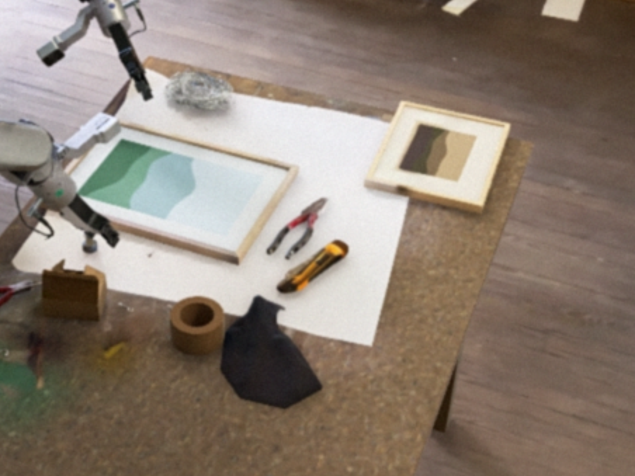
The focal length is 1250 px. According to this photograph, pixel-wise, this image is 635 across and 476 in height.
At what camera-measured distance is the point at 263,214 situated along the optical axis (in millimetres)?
2165

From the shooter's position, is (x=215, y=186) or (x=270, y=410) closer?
(x=270, y=410)

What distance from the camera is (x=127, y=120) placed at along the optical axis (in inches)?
94.05

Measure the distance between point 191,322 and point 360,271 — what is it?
30.5 centimetres

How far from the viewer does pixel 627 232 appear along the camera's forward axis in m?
3.349

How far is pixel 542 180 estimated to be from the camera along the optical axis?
350.4 centimetres

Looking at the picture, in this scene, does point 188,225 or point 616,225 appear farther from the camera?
point 616,225

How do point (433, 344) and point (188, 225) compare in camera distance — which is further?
point (188, 225)

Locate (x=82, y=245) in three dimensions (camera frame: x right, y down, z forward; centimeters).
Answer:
(-40.0, 1.2, 211.1)

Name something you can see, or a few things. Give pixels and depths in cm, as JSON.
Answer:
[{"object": "brown tape roll", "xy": [215, 334], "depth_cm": 191.6}, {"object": "black cloth", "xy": [274, 367], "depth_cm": 190.9}, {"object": "silver wire coil", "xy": [177, 82], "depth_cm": 248.0}]

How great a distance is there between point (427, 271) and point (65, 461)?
0.692 meters

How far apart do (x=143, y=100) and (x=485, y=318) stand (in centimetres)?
108.8

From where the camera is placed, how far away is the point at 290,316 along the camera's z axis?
6.571ft

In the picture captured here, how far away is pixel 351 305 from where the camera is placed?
6.657ft

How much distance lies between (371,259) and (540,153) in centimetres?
160.2

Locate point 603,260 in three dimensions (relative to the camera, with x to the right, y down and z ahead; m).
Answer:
(0.739, 0.059, 3.258)

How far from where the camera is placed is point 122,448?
1783mm

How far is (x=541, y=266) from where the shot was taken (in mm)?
3231
